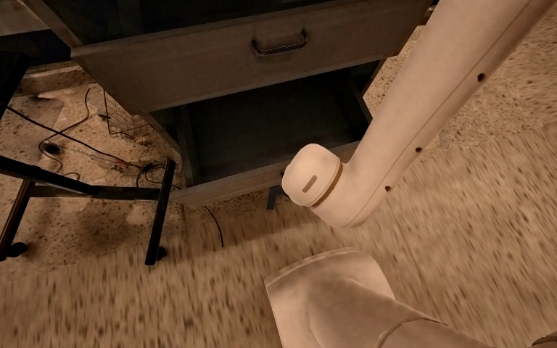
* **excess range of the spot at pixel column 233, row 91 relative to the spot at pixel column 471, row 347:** 10.4 inches
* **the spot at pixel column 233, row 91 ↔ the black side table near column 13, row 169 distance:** 27.2 inches
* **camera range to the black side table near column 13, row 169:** 24.0 inches
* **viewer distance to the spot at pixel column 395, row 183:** 10.1 inches
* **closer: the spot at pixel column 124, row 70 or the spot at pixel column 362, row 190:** the spot at pixel column 362, row 190
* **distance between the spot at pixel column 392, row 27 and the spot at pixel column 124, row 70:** 19.7 inches
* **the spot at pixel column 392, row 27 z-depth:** 16.8 inches
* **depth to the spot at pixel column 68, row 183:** 30.6 inches
